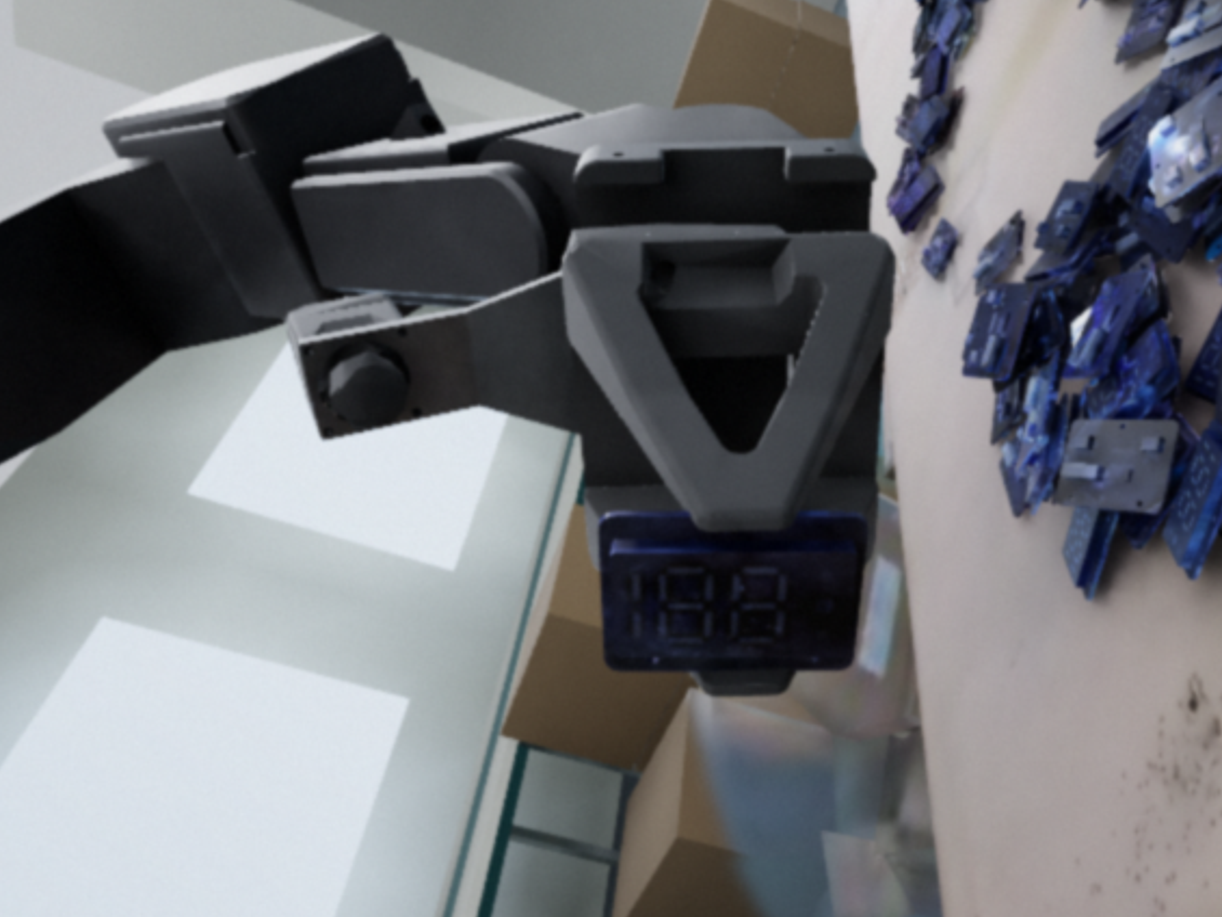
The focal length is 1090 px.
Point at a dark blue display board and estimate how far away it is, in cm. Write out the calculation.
Location: (673, 589)
Opposite edges: (601, 591), (860, 591)
Span in the image = 860 - 601 = 259 px
Real span ≈ 4.3 cm
Distance = focal length × real span / span in the image = 1090 × 4.3 / 259 = 18.1 cm
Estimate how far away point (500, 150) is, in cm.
34.1
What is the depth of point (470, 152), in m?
0.362
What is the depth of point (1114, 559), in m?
0.408
